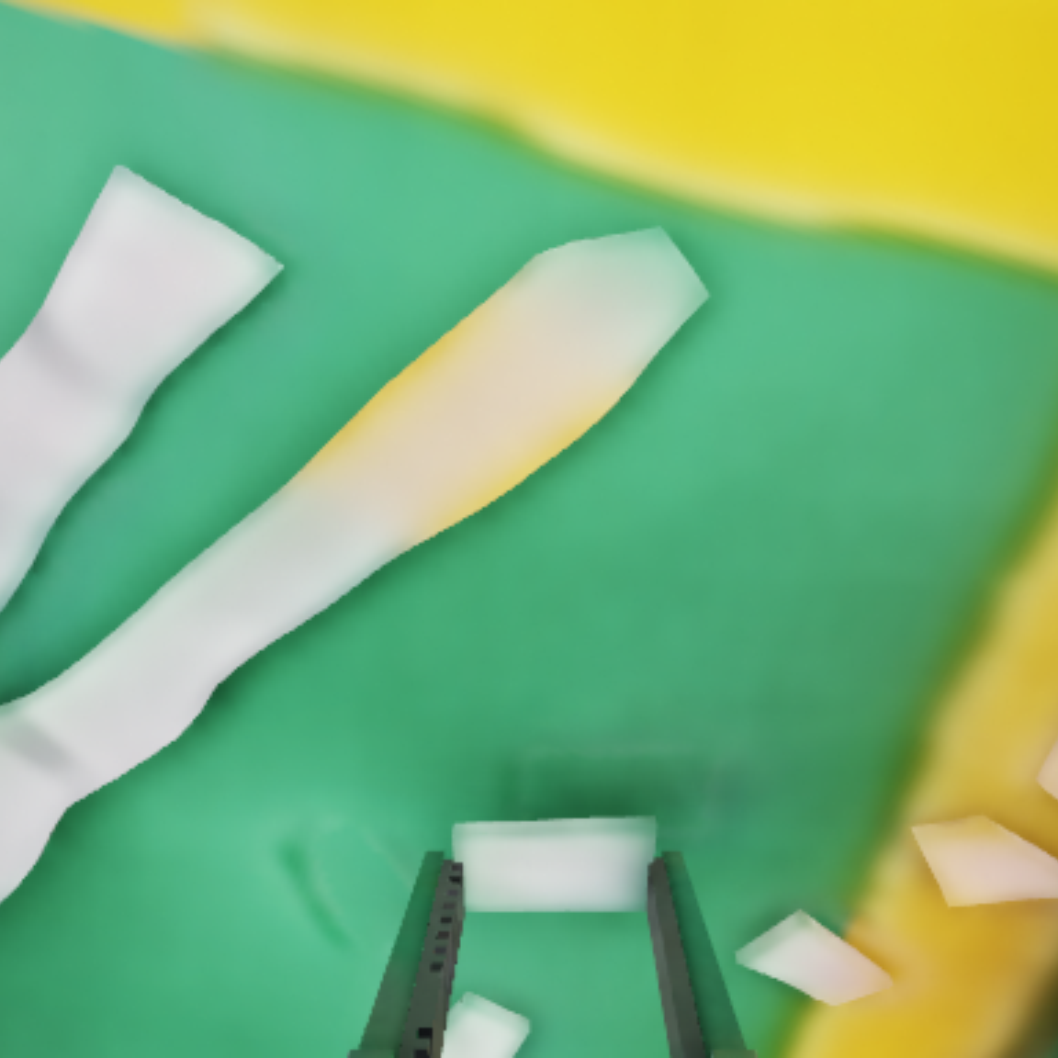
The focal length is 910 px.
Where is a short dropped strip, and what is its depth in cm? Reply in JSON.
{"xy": [177, 282], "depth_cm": 14.7}
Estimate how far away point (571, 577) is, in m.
0.172
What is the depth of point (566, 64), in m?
0.137
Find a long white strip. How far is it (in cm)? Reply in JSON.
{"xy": [307, 544], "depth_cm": 16.3}
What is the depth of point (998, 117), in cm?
14.0
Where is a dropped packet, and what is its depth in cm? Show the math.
Location: (538, 869)
Opposite edges: (462, 863), (649, 863)
Size in the image = 649 - 462 = 187 px
Actual size ~ 3.5 cm
Distance = focal length * actual size / size in the image = 910 * 3.5 / 187 = 17.0 cm
